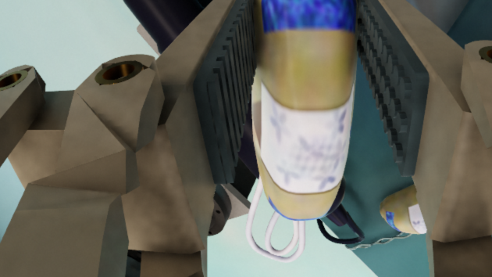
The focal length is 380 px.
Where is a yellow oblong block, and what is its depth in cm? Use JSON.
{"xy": [311, 113], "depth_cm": 8.5}
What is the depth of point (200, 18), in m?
0.072
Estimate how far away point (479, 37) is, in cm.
15.8
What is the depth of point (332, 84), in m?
0.085
